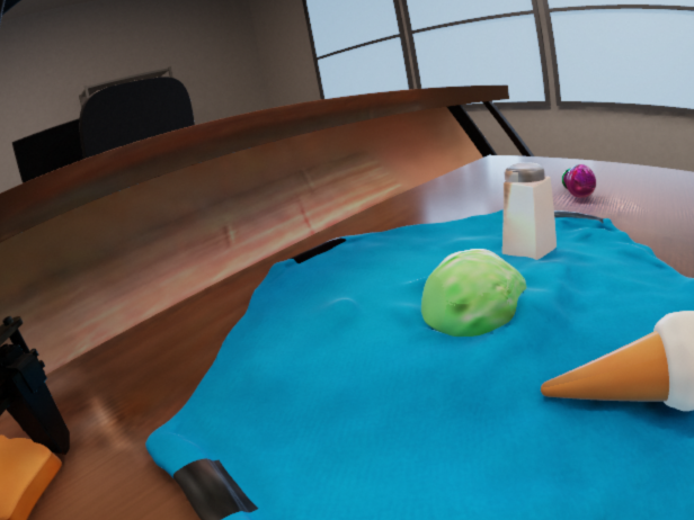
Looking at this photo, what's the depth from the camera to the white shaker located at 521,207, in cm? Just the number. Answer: 24.0
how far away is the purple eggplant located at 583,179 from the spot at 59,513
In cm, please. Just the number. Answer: 47.3
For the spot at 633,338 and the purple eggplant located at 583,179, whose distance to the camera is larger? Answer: purple eggplant located at 583,179
